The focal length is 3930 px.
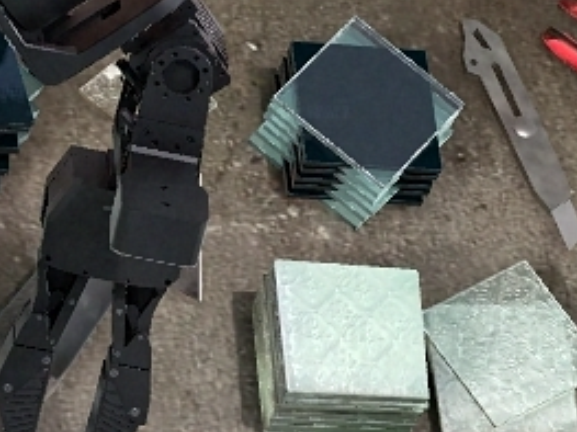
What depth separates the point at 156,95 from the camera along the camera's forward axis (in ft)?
6.989

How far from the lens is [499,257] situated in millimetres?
2543

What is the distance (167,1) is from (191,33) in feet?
0.076

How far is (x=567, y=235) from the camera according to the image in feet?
8.400

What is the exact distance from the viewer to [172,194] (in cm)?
210.2

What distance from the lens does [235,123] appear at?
8.335ft

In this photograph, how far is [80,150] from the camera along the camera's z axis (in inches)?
87.13

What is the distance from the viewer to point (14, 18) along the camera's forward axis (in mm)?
2130

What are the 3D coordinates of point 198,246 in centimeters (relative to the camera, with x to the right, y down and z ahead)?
(-4.8, 1.6, 208.9)

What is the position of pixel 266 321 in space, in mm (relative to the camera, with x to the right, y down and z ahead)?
(-14, 65, 2427)

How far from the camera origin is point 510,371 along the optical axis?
2.475 meters

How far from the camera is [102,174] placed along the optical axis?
7.184 ft

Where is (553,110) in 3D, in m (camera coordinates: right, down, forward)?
(0.177, -0.070, 2.618)
